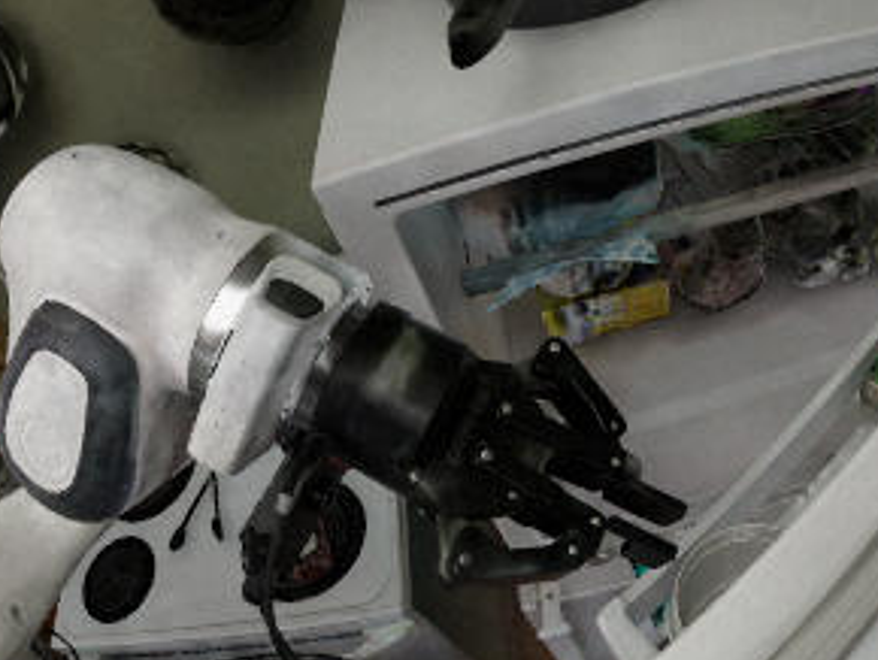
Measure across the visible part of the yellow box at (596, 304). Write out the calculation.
Actual size ≈ 16.8 cm
Endpoints: (545, 317), (668, 286)
Size in the image = sqrt((668 - 545)^2 + (317 - 286)^2) = 127 px
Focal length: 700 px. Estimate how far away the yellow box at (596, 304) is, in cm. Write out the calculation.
Depth = focal length * actual size / size in the image = 700 * 16.8 / 127 = 92.6 cm
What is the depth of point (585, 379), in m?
0.33
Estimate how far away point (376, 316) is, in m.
0.29
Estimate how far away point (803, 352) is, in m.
0.83
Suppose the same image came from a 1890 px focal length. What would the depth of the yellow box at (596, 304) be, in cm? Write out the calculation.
Depth = focal length * actual size / size in the image = 1890 * 16.8 / 127 = 250.0 cm
